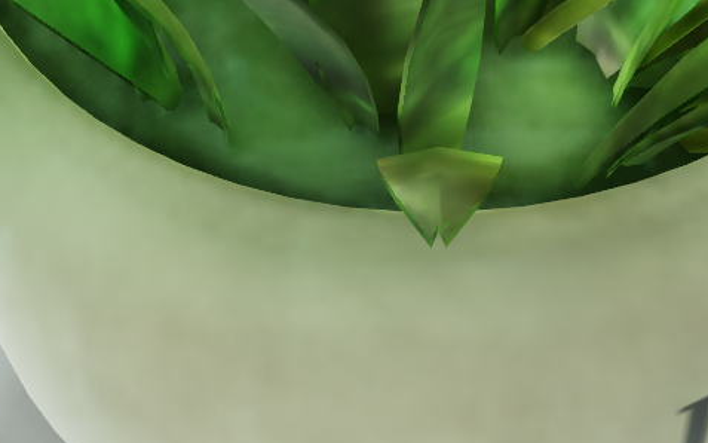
How far away from the viewer does pixel (474,329) sit?
[A] 10.3 cm [B] 6.9 cm
[A] 10.3 cm
So how far away from us is pixel (180,213) in this picture?
[A] 9.8 cm [B] 16.4 cm
[A] 9.8 cm
What's the as-the-crow-flies distance from pixel (321,231) to pixel (437,85)?
[A] 1.8 cm [B] 3.2 cm
[A] 1.8 cm
Is distance camera to pixel (573,238) smaller than 6.2 cm?
[A] No [B] Yes
[A] No
